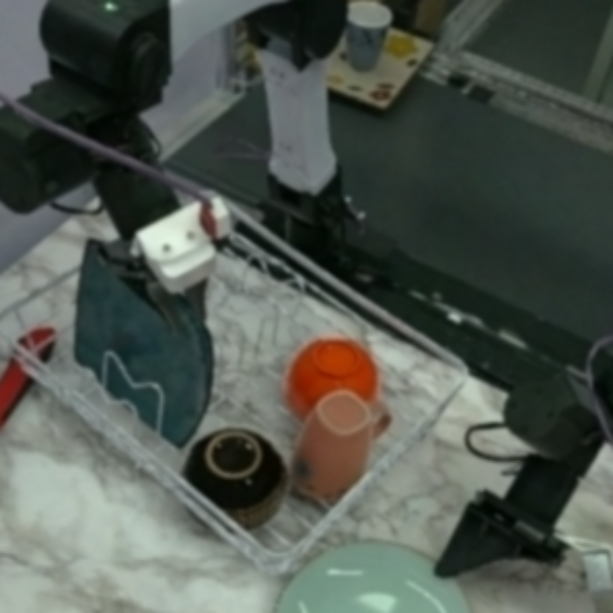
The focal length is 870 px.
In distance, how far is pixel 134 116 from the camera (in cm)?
66.5

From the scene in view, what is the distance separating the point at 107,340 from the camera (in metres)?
0.953

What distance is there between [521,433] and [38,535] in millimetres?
490

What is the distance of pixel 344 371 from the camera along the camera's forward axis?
3.078ft

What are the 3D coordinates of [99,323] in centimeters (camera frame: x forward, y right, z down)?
(94.9, -21.8, 2.1)

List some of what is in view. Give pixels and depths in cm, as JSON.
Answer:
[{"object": "white wire dish rack", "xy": [451, 358], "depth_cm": 92.2}, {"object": "gray blue cup", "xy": [358, 50], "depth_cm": 142.4}]

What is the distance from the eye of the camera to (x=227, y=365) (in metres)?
1.041

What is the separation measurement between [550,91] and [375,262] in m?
0.561

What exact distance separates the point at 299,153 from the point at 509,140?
1.738 feet

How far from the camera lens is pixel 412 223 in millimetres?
1236

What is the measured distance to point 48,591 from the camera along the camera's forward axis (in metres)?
0.836

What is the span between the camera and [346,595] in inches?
32.69

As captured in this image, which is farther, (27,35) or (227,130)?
(227,130)

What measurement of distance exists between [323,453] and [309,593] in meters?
0.138

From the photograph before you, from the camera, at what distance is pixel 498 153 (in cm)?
136.4

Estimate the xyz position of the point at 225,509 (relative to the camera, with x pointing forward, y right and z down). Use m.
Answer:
(0.836, -0.078, 0.198)

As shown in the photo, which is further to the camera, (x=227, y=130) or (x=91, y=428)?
(x=227, y=130)
